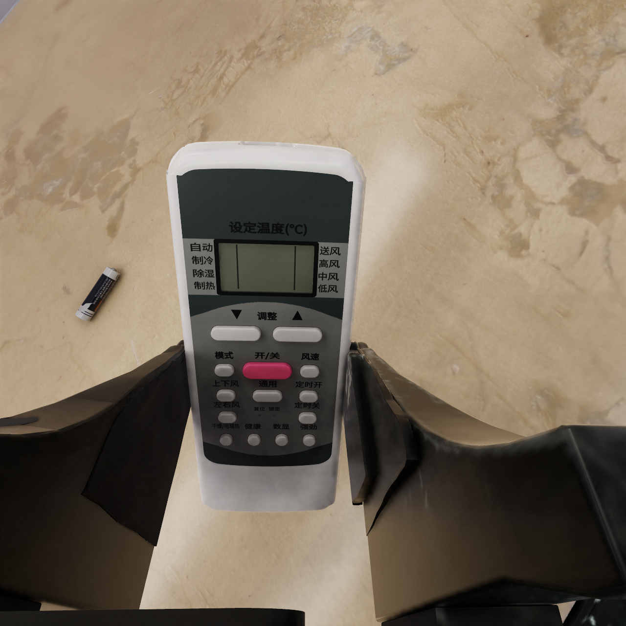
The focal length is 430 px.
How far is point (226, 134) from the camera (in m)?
0.332
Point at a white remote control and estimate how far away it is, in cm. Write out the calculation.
Pixel: (280, 315)
Edges: (182, 325), (352, 328)
Size in pixels = √((352 - 182)² + (328 - 325)²) = 170 px
Physical size ≈ 5.1 cm
Depth = focal length · physical size / size in pixels = 430 · 5.1 / 170 = 12.9 cm
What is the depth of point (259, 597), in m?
0.228
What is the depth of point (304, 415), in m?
0.142
